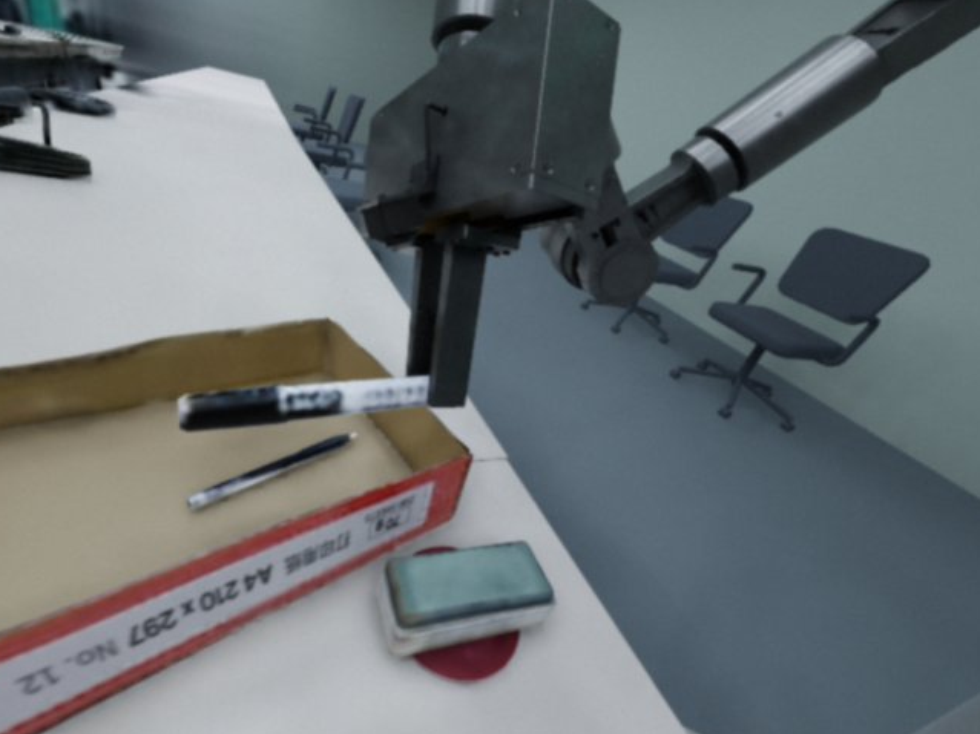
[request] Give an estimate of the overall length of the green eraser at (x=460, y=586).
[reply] About 111 millimetres
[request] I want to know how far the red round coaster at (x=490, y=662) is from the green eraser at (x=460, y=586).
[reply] About 48 millimetres
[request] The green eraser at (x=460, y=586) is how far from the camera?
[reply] About 279 millimetres
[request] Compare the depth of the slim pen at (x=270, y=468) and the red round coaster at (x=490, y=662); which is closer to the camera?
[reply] The red round coaster
